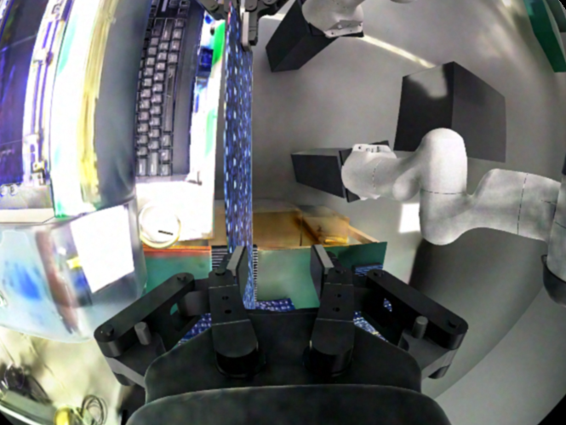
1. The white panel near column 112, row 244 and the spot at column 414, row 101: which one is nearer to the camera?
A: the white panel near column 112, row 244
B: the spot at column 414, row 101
A
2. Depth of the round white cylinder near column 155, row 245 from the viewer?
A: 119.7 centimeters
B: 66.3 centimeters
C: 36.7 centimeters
C
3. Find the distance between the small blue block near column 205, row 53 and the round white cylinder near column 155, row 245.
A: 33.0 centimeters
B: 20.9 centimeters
A
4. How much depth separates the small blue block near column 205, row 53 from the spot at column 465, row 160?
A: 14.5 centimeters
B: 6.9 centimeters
B
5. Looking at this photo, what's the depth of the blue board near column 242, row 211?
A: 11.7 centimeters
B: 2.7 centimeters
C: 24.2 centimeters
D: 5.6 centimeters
C
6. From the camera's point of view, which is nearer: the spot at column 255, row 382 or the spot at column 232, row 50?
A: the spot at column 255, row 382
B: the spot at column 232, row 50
A
